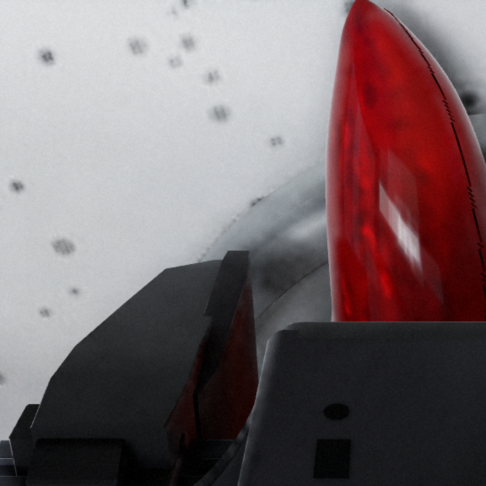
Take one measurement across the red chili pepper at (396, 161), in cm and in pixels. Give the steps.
True size ~ 1.8 cm
Opposite edges: (325, 165), (462, 158)
Apparent size = sqrt((462 - 325)**2 + (165 - 158)**2) = 137 px
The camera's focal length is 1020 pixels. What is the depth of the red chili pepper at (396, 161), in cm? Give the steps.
Distance from the camera = focal length * true size / apparent size = 1020 * 1.8 / 137 = 13.4 cm
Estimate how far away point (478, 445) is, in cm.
6.8
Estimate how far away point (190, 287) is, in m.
0.14
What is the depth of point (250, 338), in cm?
14.2
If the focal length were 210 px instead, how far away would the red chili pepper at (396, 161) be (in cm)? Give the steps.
Distance from the camera = focal length * true size / apparent size = 210 * 1.8 / 137 = 2.8 cm
